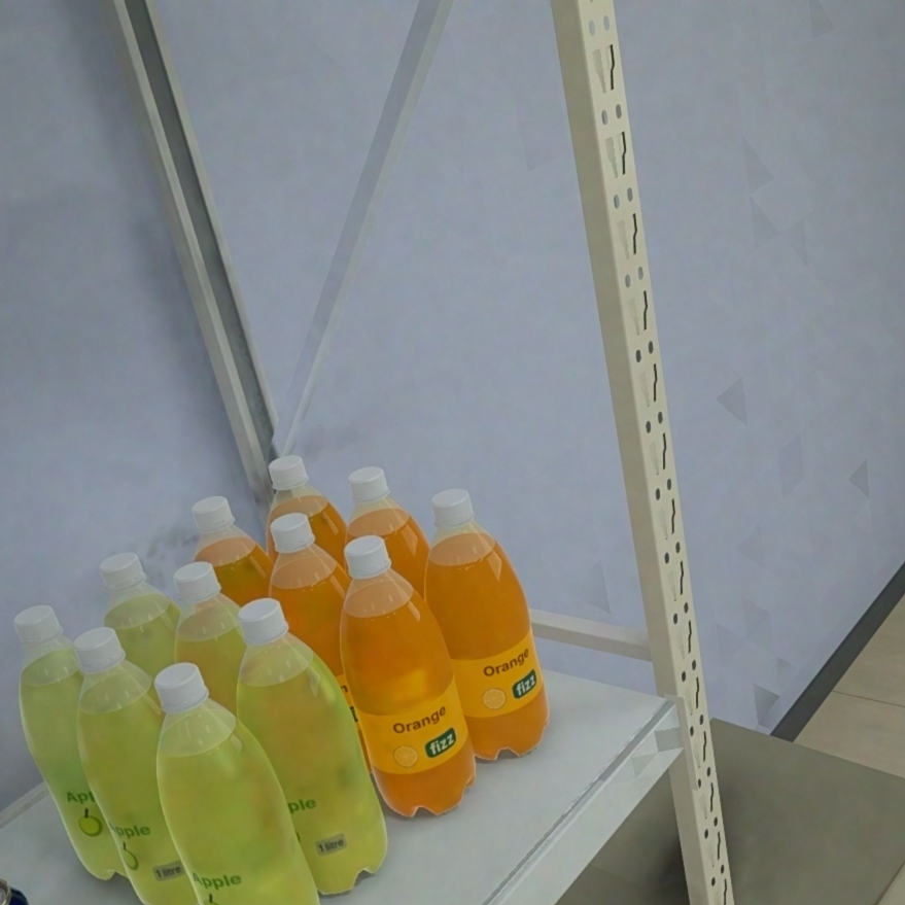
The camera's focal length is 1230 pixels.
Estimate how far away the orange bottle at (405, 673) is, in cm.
96.1
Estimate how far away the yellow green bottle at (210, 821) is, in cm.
80.0
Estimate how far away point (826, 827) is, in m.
1.846
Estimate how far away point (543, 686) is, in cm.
104.7
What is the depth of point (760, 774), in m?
1.980
